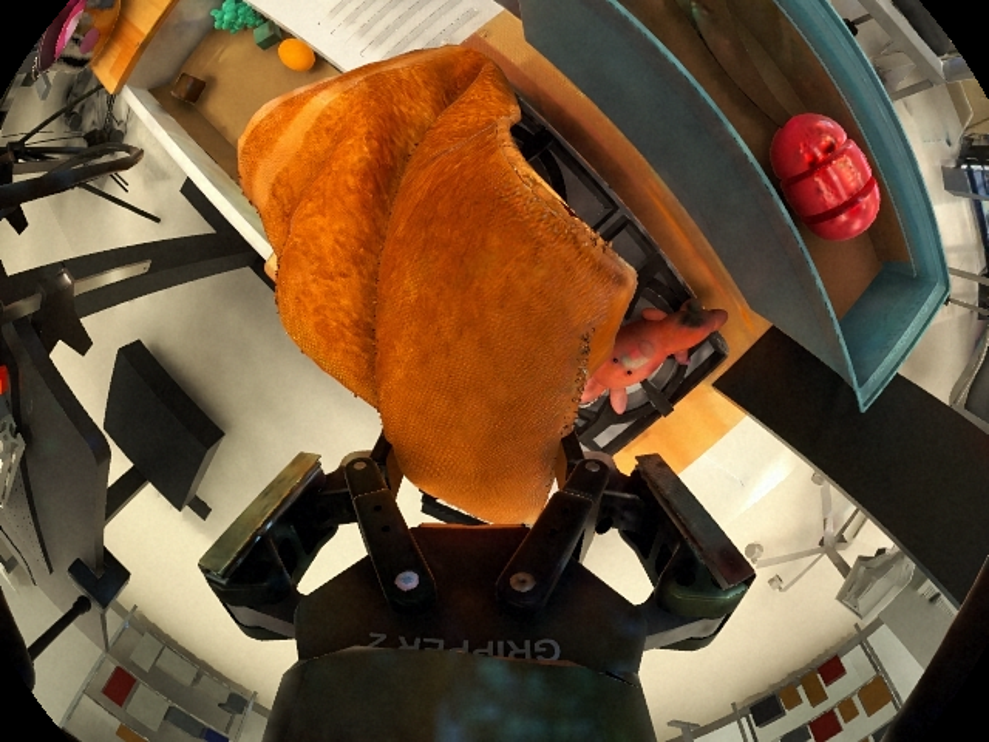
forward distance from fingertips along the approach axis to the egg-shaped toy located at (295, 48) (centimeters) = 18.9
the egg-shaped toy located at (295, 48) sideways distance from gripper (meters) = left: 0.186
